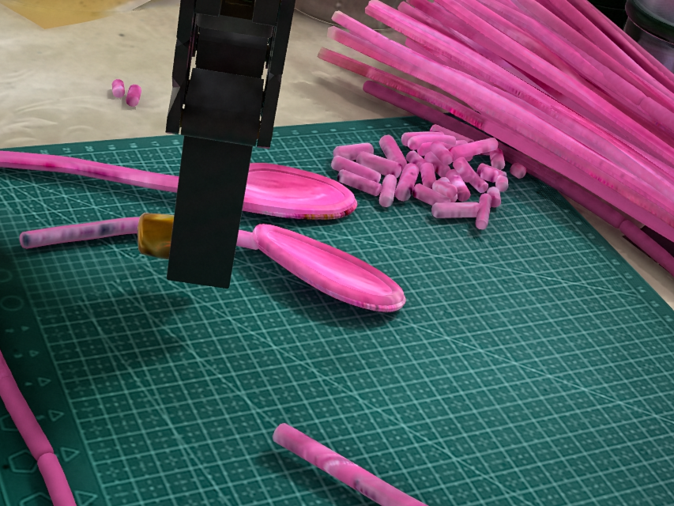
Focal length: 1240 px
ok so the point at (167, 358) and the point at (493, 172), which one is further away from the camera in this shot Answer: The point at (493, 172).
How far from the camera would you say the pink offcut seen at (386, 143) is in metres? Answer: About 0.589 meters.
Is the point at (468, 13) nearer the camera than the point at (32, 207) is? Answer: No.
Report the depth value at the point at (576, 191). Give it in metres. Answer: About 0.586 meters.
distance from the pink offcut seen at (386, 143) to the point at (468, 13) in metres? Answer: About 0.090 meters.
Give me the depth of the point at (544, 55). Give it in metres. Answer: About 0.616 meters.
Distance of the point at (66, 111) from the lens in metres? Answer: About 0.580 meters.
